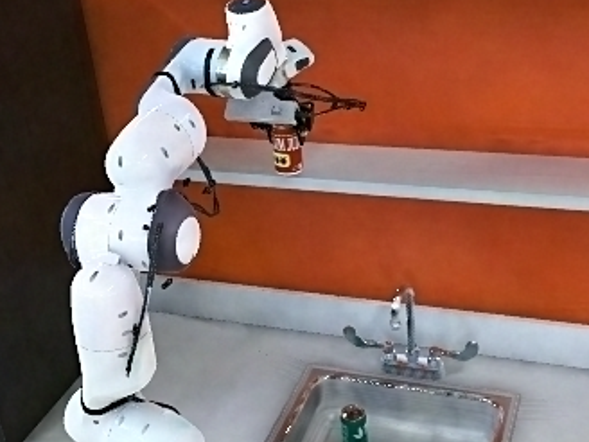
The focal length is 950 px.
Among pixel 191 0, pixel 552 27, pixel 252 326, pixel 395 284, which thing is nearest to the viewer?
pixel 552 27

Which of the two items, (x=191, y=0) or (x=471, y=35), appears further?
(x=191, y=0)

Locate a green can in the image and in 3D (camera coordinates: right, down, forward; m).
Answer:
[354,419], at (0.129, 0.427, 2.057)

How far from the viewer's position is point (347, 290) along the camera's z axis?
7.445ft

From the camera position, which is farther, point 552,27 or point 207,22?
point 207,22

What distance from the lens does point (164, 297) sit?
245.4cm

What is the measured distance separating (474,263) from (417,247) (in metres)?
0.13

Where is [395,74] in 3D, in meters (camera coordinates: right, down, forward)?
(0.210, -0.303, 1.973)

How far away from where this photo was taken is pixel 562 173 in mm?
1859

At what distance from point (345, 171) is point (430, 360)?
493 millimetres

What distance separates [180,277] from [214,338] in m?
0.19

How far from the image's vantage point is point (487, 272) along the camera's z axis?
2119 mm

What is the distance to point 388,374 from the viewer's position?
85.32 inches

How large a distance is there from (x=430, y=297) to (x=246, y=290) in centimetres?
45.4

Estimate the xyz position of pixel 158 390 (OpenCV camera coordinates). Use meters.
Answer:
(-0.313, 0.392, 2.183)

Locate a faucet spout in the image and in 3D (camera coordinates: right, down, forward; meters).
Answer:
(397, 304), at (0.217, 0.176, 2.012)

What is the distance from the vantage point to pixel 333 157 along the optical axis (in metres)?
2.02

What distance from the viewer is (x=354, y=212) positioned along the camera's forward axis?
2.16m

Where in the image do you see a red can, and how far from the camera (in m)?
(288,160), 1.872 m

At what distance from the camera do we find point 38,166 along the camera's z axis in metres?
2.04
